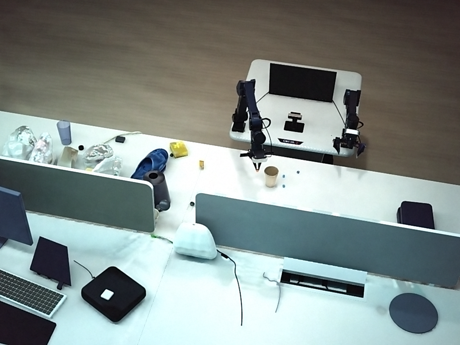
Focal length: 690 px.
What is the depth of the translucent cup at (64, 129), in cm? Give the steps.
True size ≈ 14.1 cm
Endpoints: (62, 120), (68, 145)
Size in pixels = √((68 − 62)² + (145 − 120)²) = 26 px
Depth = focal length × true size / size in pixels = 690 × 14.1 / 26 = 374.2 cm
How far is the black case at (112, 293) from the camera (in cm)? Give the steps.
True size ≈ 20.5 cm
Endpoints: (98, 311), (127, 275)
Size in pixels = √((127 − 98)² + (311 − 275)²) = 46 px
Depth = focal length × true size / size in pixels = 690 × 20.5 / 46 = 307.5 cm
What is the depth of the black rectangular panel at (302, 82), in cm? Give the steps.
True size ≈ 37.9 cm
Endpoints: (269, 78), (334, 87)
Size in pixels = √((334 − 269)² + (87 − 78)²) = 66 px
Depth = focal length × true size / size in pixels = 690 × 37.9 / 66 = 396.2 cm
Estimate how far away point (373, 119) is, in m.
5.181
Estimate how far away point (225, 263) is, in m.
3.177
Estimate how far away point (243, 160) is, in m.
3.698
